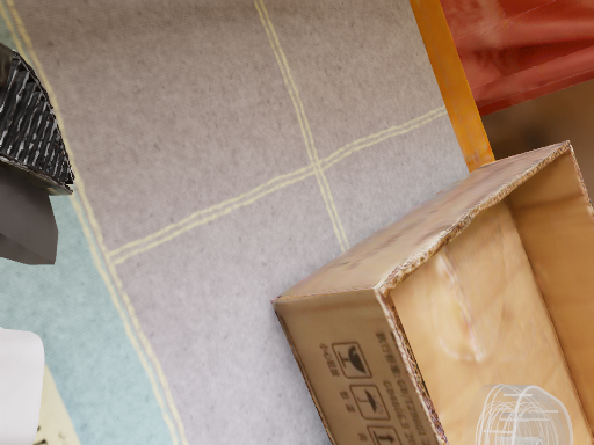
- What's the depth to the point at [492, 316]?
- The depth is 48.7 cm.
- Estimate the distance between the camera and the point at [370, 430].
- I'd estimate 35.7 cm.
- Work out how far the point at [292, 351] is from the point at [492, 316].
- Around 17.9 cm.
- Let me know the depth of the point at [497, 292].
- Depth: 49.7 cm.
- I'm trying to figure out if the point at [515, 213] or the point at [292, 351] is closer to the camera. Which?
- the point at [292, 351]
